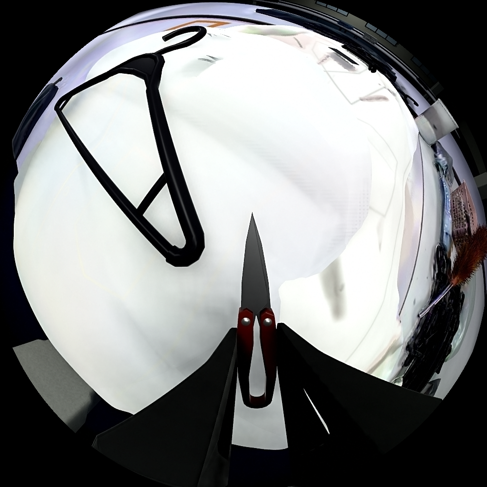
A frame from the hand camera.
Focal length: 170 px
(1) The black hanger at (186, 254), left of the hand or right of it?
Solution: Left.
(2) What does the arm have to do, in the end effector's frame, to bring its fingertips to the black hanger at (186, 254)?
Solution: 42 mm to the left, 31 mm up, 34 mm forward.
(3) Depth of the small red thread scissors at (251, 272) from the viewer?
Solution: 77 mm.
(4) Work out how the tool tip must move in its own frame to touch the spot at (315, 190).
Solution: 47 mm to the right, 72 mm up, 61 mm forward.
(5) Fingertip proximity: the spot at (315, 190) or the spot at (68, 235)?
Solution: The spot at (315, 190).
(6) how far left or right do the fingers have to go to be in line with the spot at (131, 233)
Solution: 104 mm to the left.
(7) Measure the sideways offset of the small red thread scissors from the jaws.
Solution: 3 mm to the left.
